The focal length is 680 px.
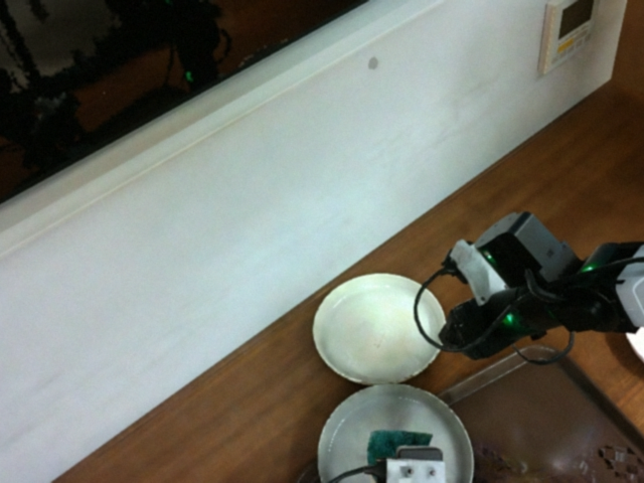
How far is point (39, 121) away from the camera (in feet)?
2.12

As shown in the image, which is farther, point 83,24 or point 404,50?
point 404,50

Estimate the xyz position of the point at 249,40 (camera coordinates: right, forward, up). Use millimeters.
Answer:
(-81, 751, 222)

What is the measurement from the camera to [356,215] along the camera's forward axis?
997 millimetres

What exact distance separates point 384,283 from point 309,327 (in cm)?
13.1

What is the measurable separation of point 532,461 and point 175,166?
0.54 meters

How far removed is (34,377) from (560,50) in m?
0.90

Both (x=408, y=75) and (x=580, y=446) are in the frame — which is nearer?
(x=580, y=446)

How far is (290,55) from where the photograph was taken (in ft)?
2.59

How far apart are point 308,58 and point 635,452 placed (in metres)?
0.61

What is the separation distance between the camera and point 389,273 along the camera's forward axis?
1041 mm

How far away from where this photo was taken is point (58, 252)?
693mm

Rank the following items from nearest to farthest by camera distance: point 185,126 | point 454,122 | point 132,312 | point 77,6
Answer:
point 77,6 → point 185,126 → point 132,312 → point 454,122

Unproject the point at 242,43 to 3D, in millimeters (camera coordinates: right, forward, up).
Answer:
(-88, 748, 217)

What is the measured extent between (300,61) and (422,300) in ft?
1.28

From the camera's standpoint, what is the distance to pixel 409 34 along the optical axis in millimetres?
857

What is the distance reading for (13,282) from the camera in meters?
0.68

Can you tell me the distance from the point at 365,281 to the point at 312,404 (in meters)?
0.21

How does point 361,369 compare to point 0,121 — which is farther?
point 361,369

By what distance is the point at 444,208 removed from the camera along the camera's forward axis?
1.12 meters

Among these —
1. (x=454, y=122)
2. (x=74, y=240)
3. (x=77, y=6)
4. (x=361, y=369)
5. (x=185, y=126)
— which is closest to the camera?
(x=77, y=6)

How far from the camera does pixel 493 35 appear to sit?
0.97 meters

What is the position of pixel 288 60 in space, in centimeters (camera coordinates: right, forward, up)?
(-3.9, 79.1, 21.0)
